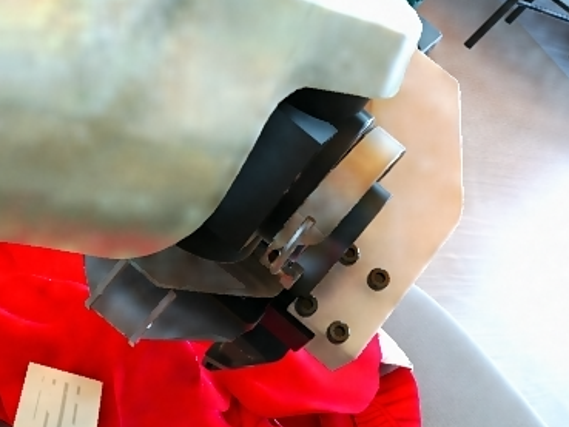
Looking from the camera, how much further away is pixel (463,145) than pixel (71,99)? About 1701 millimeters
Who's farther from the camera here, pixel (23,165) or pixel (469,94)? Pixel (469,94)
distance from camera to pixel (162,47)? About 167 millimeters
distance camera pixel (272,370) About 412 millimeters
From the camera, how far is pixel (307,141)? About 202 millimeters
Distance of pixel (463,145) relative to pixel (307,141)? About 1693 millimeters
